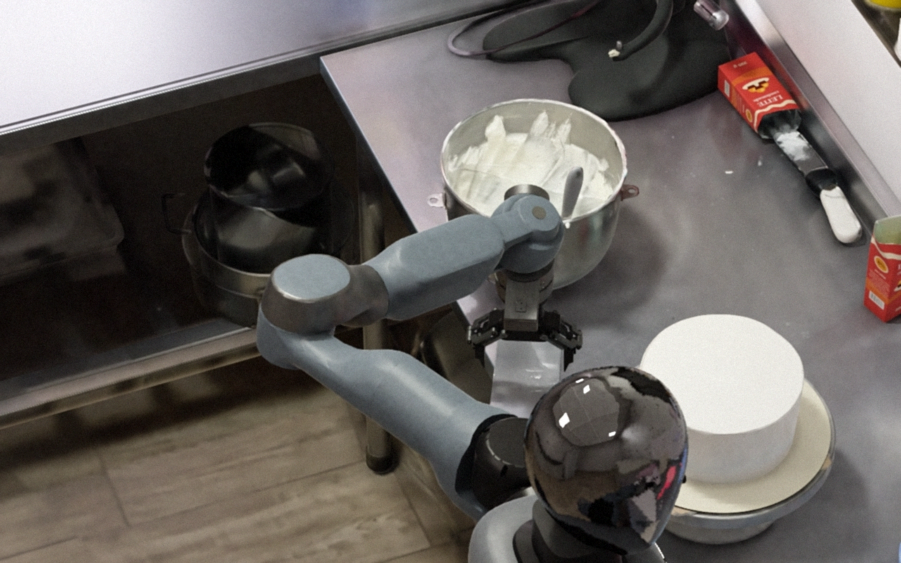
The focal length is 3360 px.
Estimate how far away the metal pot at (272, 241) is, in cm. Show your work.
Physical span: about 19.5 cm
Edge pixels: (211, 206), (331, 187)
Apparent span = sqrt((331 - 211)^2 + (206 - 187)^2) = 121 px
Depth = focal length * physical span / apparent span = 3360 * 19.5 / 121 = 541.5 cm
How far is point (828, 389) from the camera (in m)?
4.419
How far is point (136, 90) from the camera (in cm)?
485.0
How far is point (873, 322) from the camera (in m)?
4.506
